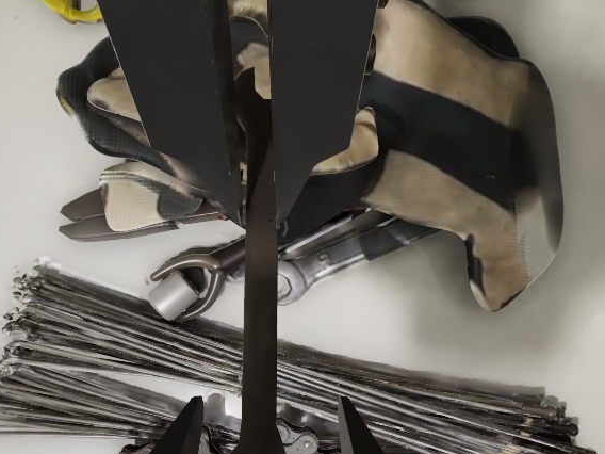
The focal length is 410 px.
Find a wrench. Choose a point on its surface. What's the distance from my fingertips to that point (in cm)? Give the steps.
Where the fingertips would meet: pixel (270, 402), depth: about 8.8 cm
Wrench: pixel (221, 264), depth: about 19.6 cm
Forward = object depth - fingertip depth = 19.6 - 8.8 = 10.8 cm
Right of the fingertips: about -2.7 cm
Down from the fingertips: about -3.4 cm
Distance = sqrt(forward^2 + right^2 + down^2) = sqrt(10.8^2 + (-2.7)^2 + (-3.4)^2) = 11.6 cm
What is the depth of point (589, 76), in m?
0.21
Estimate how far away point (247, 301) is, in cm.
9.5
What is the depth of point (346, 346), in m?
0.21
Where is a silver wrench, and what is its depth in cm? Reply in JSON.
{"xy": [322, 266], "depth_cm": 20.3}
